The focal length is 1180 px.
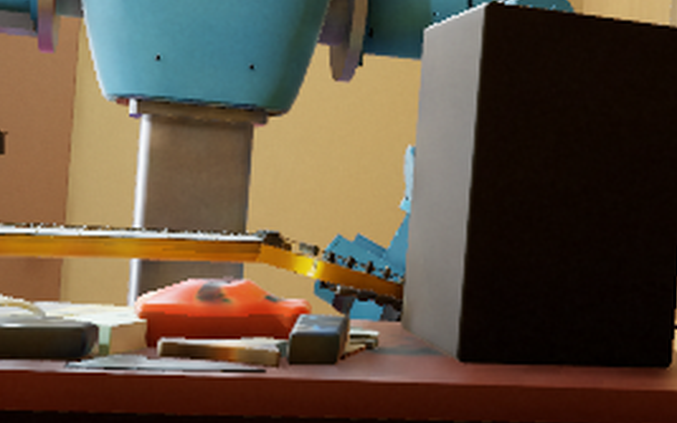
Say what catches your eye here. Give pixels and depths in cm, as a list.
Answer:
- yellow electric guitar (82,244): 88.9 cm
- black loudspeaker (513,127): 79.1 cm

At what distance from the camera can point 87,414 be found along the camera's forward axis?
2.272 ft

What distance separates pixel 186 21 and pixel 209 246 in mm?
478

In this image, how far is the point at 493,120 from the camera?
31.03 inches

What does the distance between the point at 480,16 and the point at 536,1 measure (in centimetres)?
63.1

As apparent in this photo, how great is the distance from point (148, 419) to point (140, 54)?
2.288 ft

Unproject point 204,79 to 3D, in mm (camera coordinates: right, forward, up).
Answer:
(-145, 1333, 145)

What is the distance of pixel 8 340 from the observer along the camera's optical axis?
0.71 metres

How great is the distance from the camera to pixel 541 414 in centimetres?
72.4

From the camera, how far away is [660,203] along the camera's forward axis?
2.677ft

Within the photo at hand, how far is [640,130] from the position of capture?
0.81 m

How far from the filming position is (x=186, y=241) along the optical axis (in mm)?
909

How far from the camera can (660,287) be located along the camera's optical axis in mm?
819

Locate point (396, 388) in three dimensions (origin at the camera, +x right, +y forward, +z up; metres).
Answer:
(0.035, 0.712, -0.106)
